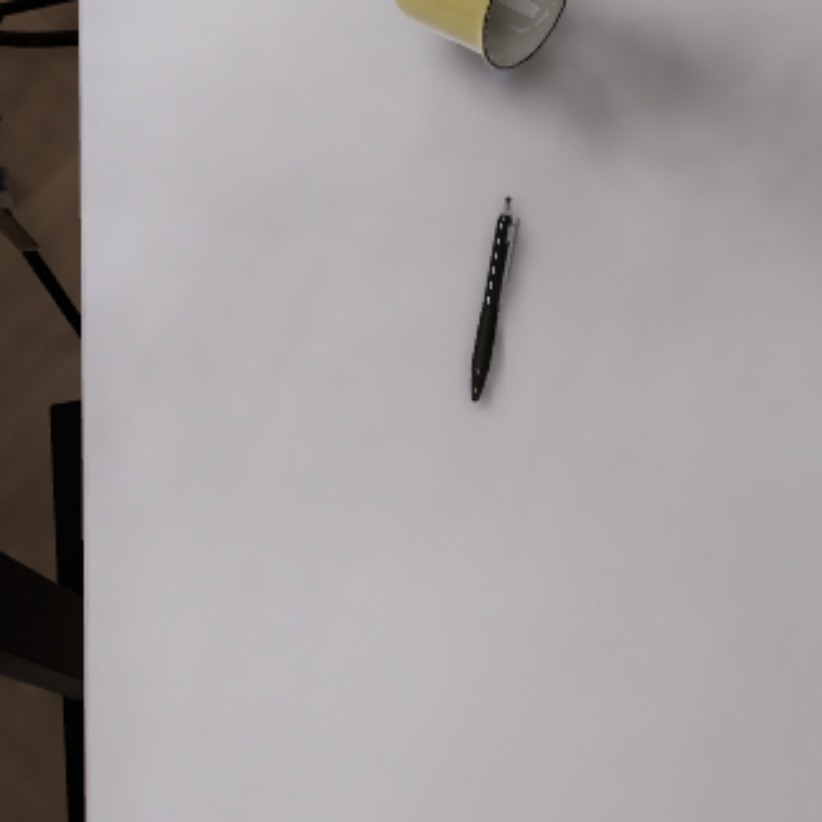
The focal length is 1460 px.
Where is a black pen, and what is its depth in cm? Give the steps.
Position in the image: (480, 361)
Endpoints: (475, 403), (511, 205)
Apparent size = √((511 - 475)² + (403 - 205)²) = 201 px
Physical size ≈ 13.4 cm
Distance = focal length · physical size / apparent size = 1460 · 13.4 / 201 = 97.3 cm
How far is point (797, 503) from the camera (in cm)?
86.4
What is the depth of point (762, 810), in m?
0.803
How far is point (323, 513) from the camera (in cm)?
88.4
